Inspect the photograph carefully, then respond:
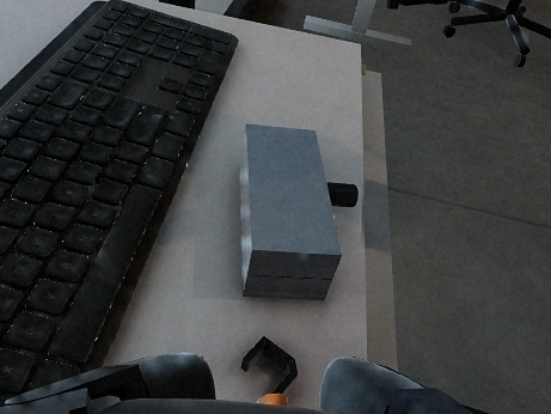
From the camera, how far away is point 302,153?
295 millimetres

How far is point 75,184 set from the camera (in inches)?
10.96

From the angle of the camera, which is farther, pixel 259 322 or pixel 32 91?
pixel 32 91

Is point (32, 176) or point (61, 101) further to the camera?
point (61, 101)

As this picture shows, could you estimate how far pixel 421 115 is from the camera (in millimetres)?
1929

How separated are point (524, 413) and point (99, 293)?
3.646 ft

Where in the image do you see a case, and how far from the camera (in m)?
[287,244], 0.239 m

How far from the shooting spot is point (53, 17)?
449 millimetres

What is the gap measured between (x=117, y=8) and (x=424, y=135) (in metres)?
1.546

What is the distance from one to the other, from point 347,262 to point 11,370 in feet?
0.583

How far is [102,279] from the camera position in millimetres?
239

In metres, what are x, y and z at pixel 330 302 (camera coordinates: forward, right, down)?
(0.266, 0.029, 0.051)

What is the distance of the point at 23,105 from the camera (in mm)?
314

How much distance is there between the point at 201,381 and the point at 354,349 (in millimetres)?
135

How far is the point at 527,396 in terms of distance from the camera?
1.099 meters

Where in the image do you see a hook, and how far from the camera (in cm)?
(280, 355), 22.4 cm

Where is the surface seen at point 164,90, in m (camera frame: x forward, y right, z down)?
(0.370, -0.082, -0.086)

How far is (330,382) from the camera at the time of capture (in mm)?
132
